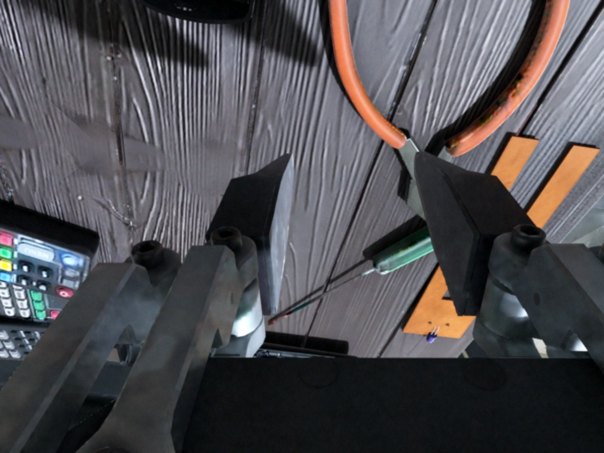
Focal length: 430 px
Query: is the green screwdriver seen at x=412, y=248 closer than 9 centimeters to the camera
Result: no
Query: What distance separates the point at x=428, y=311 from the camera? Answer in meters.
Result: Depth: 0.266 meters.
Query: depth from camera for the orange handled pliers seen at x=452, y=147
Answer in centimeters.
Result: That's 17.7 centimeters.
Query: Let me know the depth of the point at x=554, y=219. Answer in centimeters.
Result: The camera is 21.3 centimeters from the point at x=554, y=219.
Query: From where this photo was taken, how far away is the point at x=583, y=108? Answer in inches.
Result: The point at x=583, y=108 sits about 6.8 inches away.
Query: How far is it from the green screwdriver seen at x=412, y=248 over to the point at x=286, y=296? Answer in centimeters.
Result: ~8.7 centimeters
